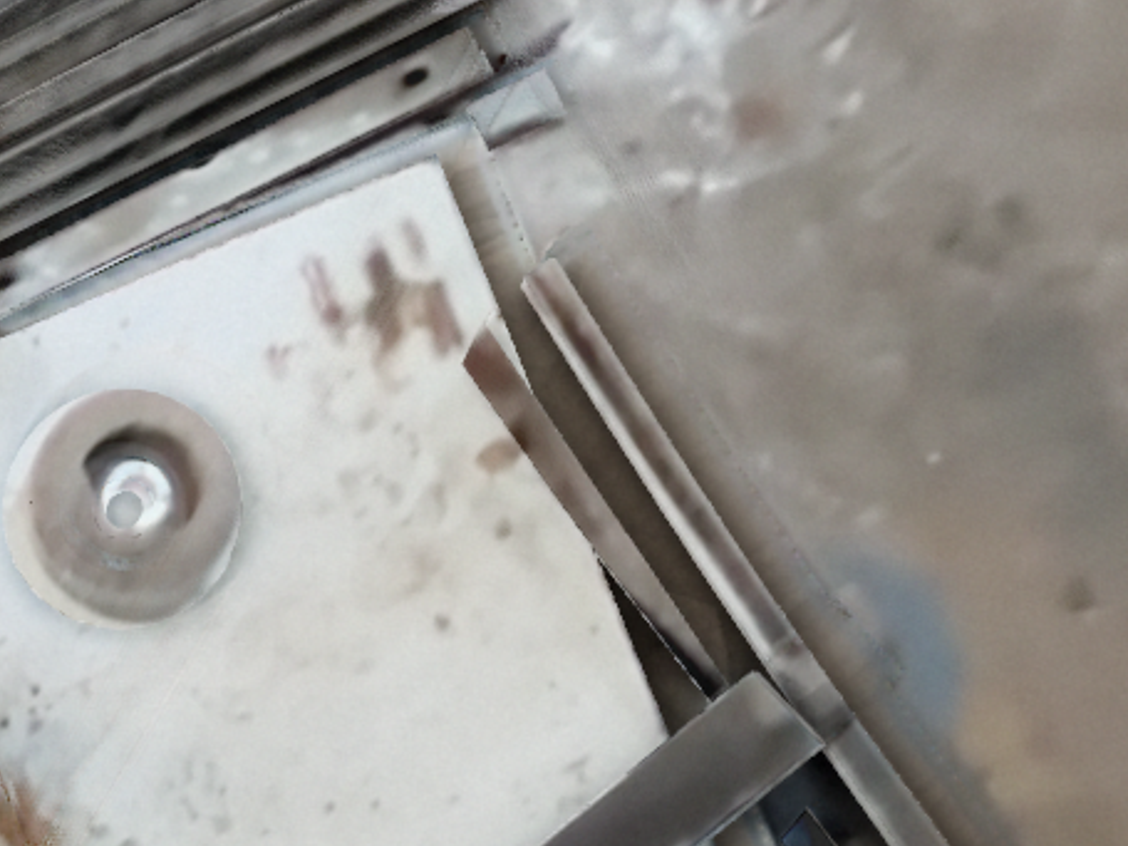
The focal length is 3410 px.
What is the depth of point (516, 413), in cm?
140.5
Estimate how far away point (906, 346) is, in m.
1.420
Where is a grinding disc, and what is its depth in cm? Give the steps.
Location: (43, 544)
Opposite edges: (2, 508), (242, 508)
Size in the image = 242 - 2 = 240 px
Actual size ≈ 10.0 cm
Distance = focal length · actual size / size in the image = 3410 · 10.0 / 240 = 142.1 cm
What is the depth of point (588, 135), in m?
1.447
